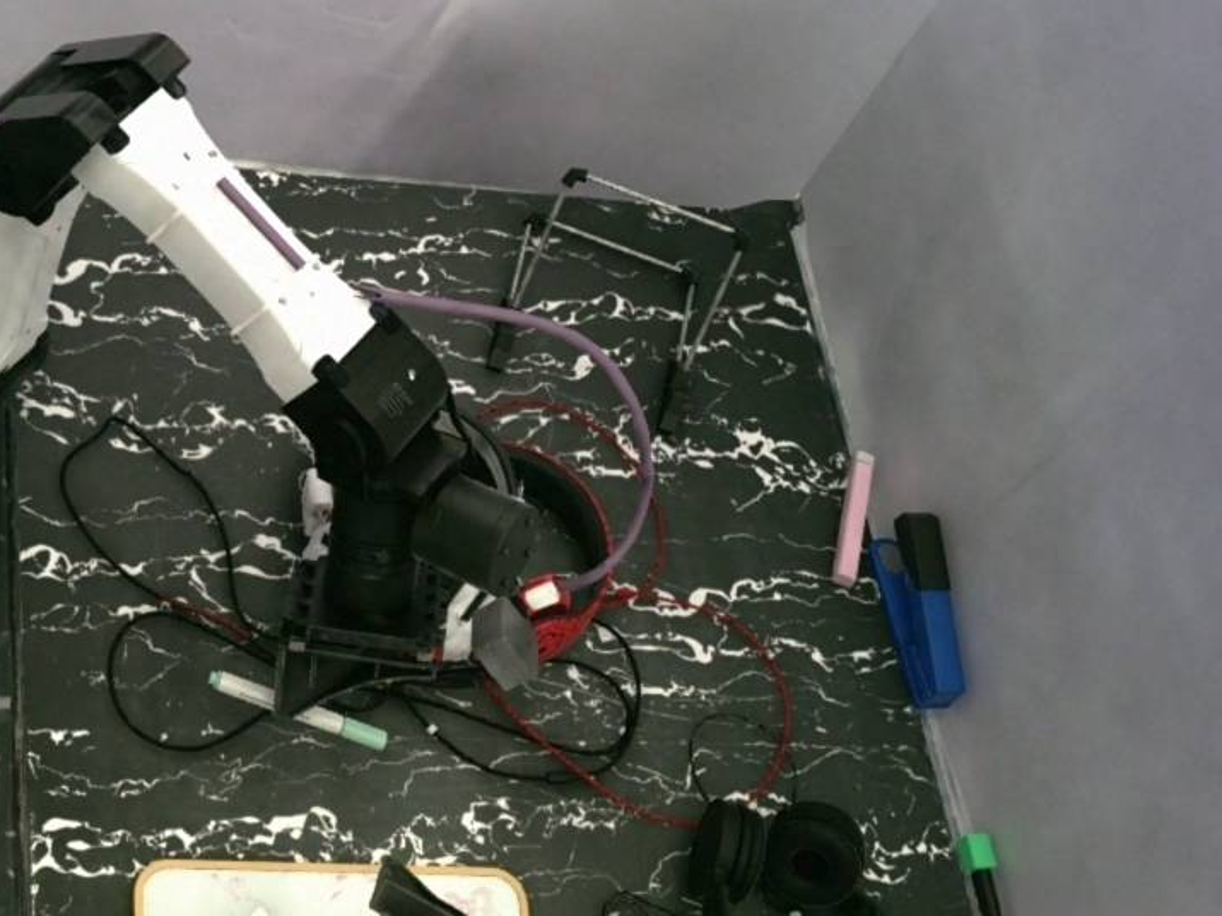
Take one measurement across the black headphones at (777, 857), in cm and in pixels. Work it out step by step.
True span ≈ 12.3 cm
Endpoints: (690, 857), (866, 857)
Span in pixels = 866 - 690 = 176 px
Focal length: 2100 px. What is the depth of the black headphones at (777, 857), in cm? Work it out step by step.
Depth = focal length × true span / span in pixels = 2100 × 12.3 / 176 = 146.8 cm
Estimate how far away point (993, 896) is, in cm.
158.4
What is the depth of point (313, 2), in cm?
165.0
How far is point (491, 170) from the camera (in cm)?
185.5
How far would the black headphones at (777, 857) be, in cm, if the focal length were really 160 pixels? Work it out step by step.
Depth = focal length × true span / span in pixels = 160 × 12.3 / 176 = 11.2 cm
